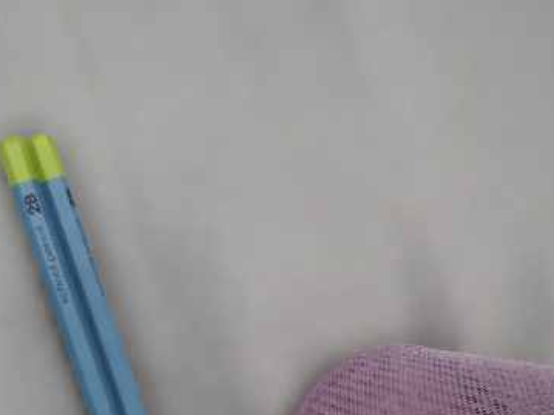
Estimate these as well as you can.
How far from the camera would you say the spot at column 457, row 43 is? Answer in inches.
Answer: The depth is 9.0 in.
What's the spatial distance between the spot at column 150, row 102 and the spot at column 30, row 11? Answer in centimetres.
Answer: Somewhere around 4.0 cm.
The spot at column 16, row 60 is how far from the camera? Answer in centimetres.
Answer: Close to 16.7 cm.
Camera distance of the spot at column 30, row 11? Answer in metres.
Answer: Close to 0.170 m.
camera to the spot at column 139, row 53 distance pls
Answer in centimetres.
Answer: Somewhere near 18.2 cm.
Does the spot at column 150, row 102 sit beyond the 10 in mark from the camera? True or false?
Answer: false
